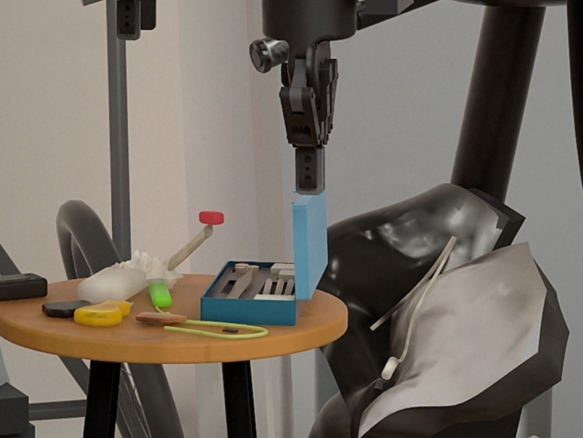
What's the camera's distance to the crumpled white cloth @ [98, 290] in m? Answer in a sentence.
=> The scene depth at the crumpled white cloth @ [98, 290] is 2.06 m.
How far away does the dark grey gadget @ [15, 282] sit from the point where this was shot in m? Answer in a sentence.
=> The camera sees the dark grey gadget @ [15, 282] at a depth of 2.09 m.
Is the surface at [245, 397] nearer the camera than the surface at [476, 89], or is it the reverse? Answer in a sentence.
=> Of the two, the surface at [245, 397] and the surface at [476, 89], the one nearest the camera is the surface at [245, 397].
